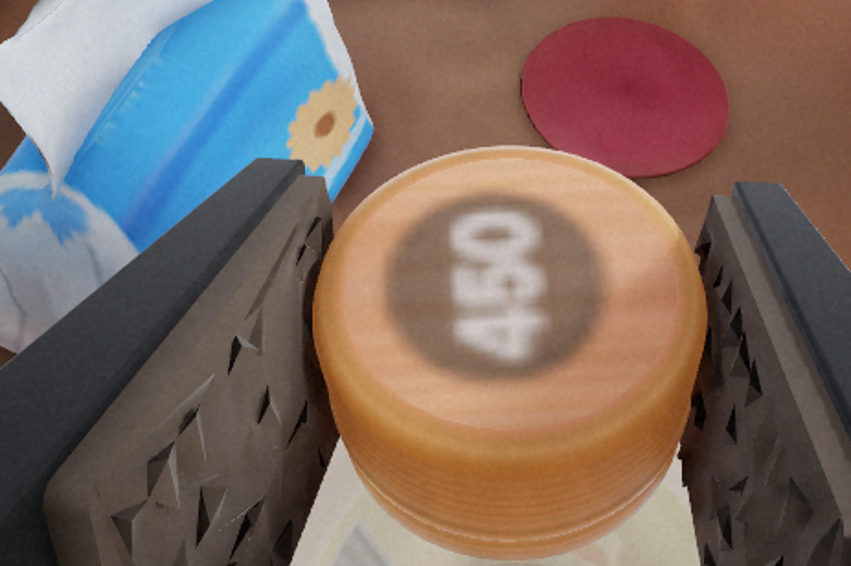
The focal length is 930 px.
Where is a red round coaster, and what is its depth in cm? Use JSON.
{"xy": [666, 85], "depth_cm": 41.8}
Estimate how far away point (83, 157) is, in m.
0.267
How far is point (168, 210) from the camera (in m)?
0.281
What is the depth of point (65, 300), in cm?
27.8
